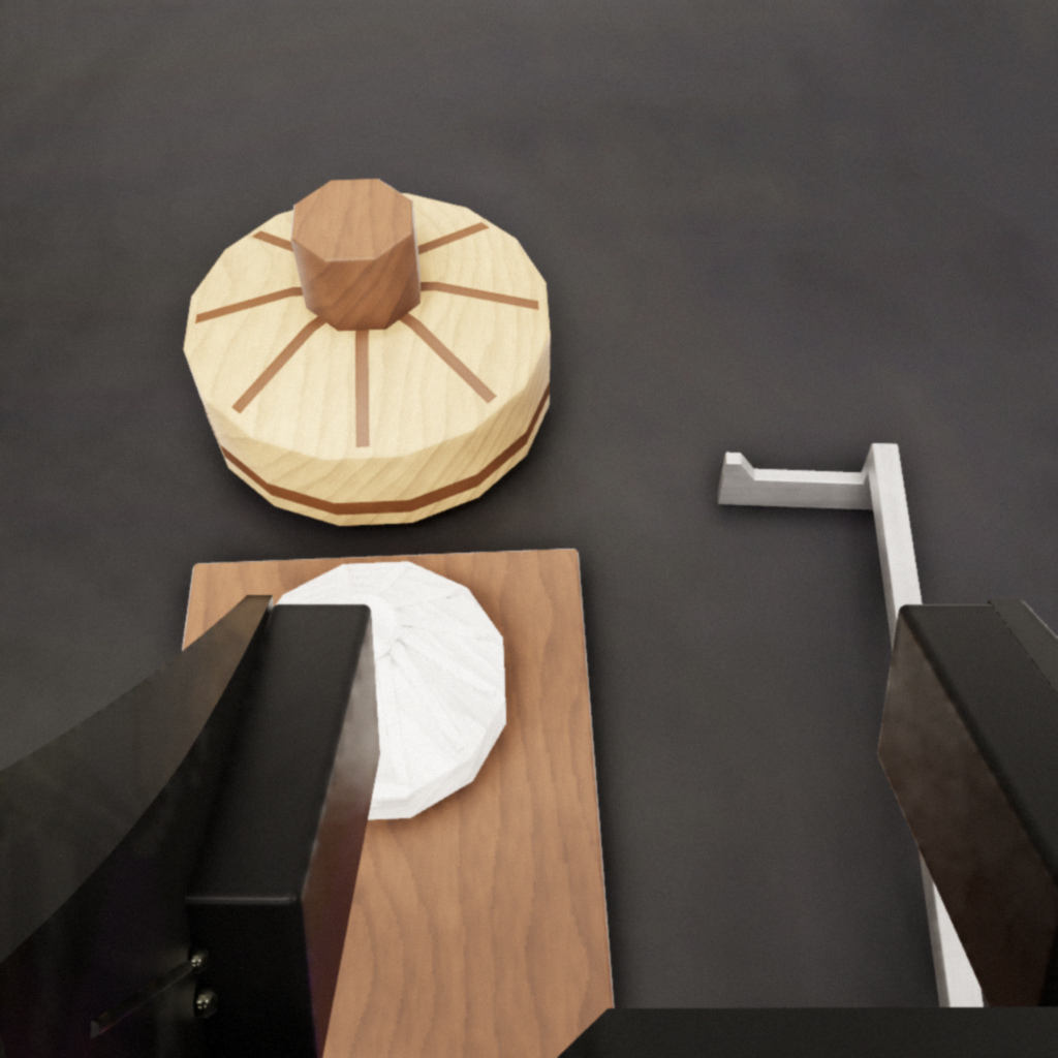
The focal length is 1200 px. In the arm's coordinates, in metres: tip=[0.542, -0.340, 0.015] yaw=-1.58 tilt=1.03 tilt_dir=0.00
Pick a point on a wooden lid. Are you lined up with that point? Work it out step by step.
Wooden lid: pixel (319, 313)
Spot straight below the gripper: (600, 901)
Error right in the picture: about -0.052 m
Error up in the picture: about 0.104 m
Picture right, in the arm's axes = (cos(yaw), sin(yaw)) = (cos(-1.58), sin(-1.58)) = (-0.009, -1.000)
Picture up, in the arm's axes = (-sin(yaw), cos(yaw)) = (1.000, -0.009)
Move = error right * picture right + error up * picture up = -0.052 * (-0.009, -1.000) + 0.104 * (1.000, -0.009) = (0.104, 0.051) m
Goal = tip + move = (0.542, -0.340) + (0.104, 0.051) = (0.646, -0.289) m
Distance to move = sqrt(0.104^2 + 0.051^2) = 0.116 m
Lined up (within 0.02 m)? 0.116 >= 0.02, so no
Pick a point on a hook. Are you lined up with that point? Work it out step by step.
Hook: pixel (888, 505)
Spot straight below the gripper: (600, 901)
Error right in the picture: about 0.054 m
Error up in the picture: about 0.071 m
Picture right, in the arm's axes = (cos(yaw), sin(yaw)) = (cos(-1.58), sin(-1.58)) = (-0.009, -1.000)
Picture up, in the arm's axes = (-sin(yaw), cos(yaw)) = (1.000, -0.009)
Move = error right * picture right + error up * picture up = 0.054 * (-0.009, -1.000) + 0.071 * (1.000, -0.009) = (0.071, -0.055) m
Goal = tip + move = (0.542, -0.340) + (0.071, -0.055) = (0.613, -0.395) m
Distance to move = sqrt(0.071^2 + (-0.055)^2) = 0.090 m
Lined up (within 0.02 m)? 0.090 >= 0.02, so no
